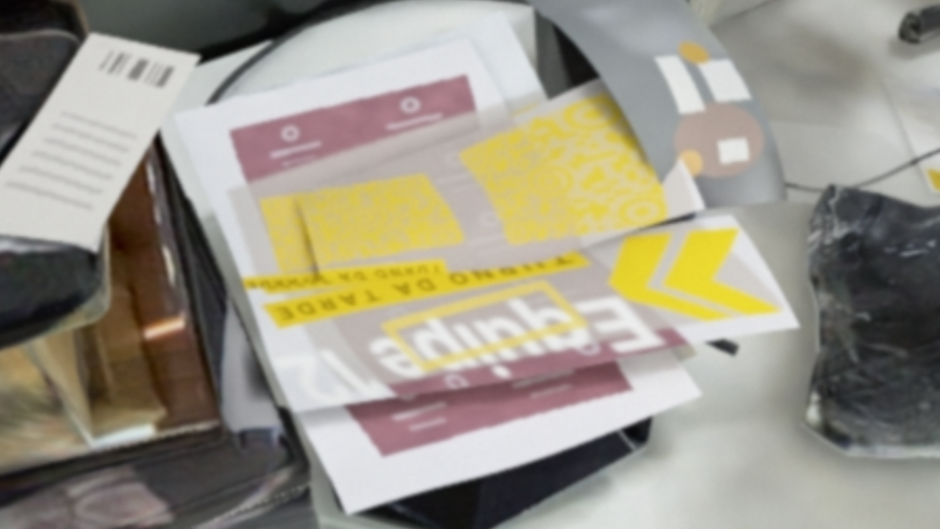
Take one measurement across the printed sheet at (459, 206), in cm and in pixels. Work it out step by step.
Real size ~ 21.3 cm
Opposite edges: (315, 254), (643, 146)
Size in the image = sqrt((643 - 315)**2 + (254 - 146)**2) = 345 px
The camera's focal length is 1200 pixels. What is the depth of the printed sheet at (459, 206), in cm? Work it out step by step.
Distance = focal length * real size / size in the image = 1200 * 21.3 / 345 = 74.1 cm
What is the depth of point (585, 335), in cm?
68.7
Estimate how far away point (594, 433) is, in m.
0.67
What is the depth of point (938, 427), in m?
0.80
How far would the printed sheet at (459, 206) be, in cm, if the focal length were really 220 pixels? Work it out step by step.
Distance = focal length * real size / size in the image = 220 * 21.3 / 345 = 13.6 cm
